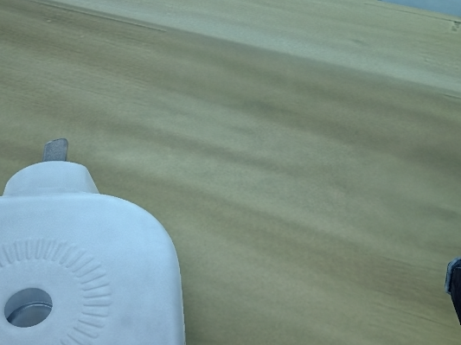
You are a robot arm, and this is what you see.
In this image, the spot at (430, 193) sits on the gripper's right.
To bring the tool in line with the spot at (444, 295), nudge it right.
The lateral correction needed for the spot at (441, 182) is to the right.
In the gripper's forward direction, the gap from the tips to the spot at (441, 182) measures eleven centimetres.
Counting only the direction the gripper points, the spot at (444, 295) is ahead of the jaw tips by seven centimetres.
